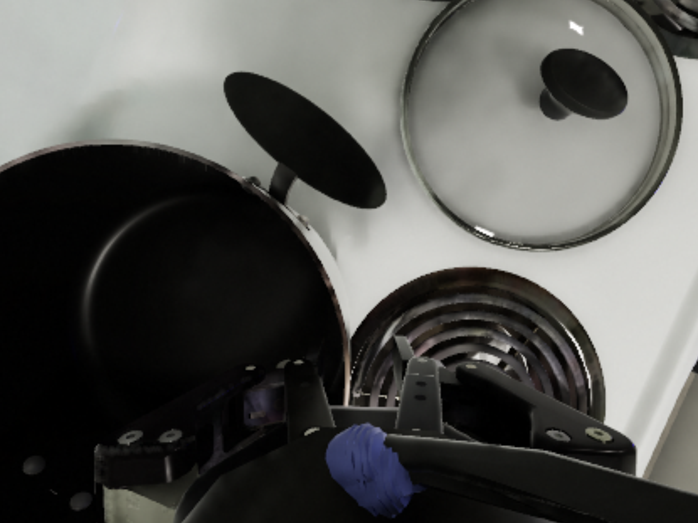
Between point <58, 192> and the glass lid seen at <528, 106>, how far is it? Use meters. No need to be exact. approximately 0.32 meters
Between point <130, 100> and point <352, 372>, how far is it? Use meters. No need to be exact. approximately 0.30 meters
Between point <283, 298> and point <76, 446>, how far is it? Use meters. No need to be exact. approximately 0.17 meters
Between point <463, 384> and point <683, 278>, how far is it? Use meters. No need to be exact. approximately 0.29 meters
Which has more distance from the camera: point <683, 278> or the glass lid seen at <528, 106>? point <683, 278>
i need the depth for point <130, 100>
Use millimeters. approximately 260 millimeters
